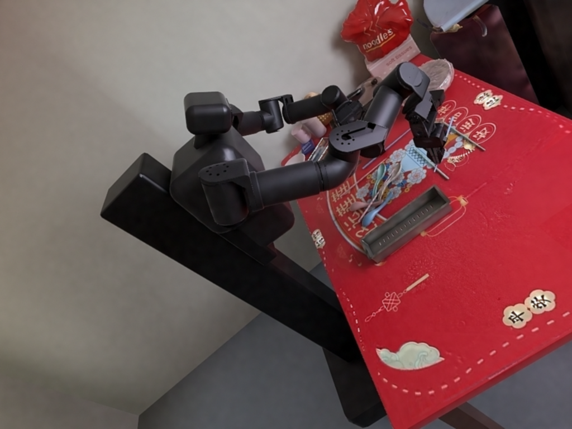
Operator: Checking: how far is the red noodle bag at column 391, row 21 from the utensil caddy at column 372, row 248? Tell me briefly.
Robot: ~0.98m
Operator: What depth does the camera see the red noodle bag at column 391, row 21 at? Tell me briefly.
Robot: Somewhere near 1.57m.
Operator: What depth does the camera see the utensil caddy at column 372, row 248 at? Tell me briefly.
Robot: Looks like 1.23m.
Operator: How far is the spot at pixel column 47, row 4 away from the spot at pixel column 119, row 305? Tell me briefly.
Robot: Estimated: 1.59m.
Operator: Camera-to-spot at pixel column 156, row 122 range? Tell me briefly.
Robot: Around 1.77m.
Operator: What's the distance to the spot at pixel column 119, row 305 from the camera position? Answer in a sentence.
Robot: The depth is 2.29m.
